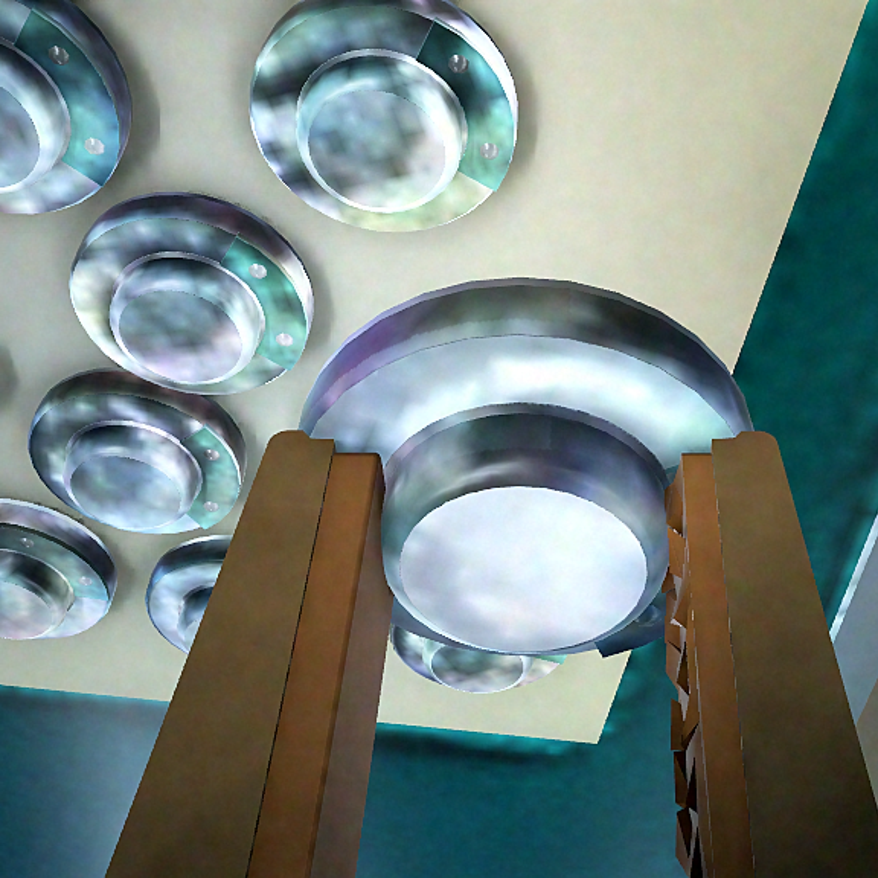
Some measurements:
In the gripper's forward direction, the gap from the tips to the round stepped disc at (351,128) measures 76 millimeters.
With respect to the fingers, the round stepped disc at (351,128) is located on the left.
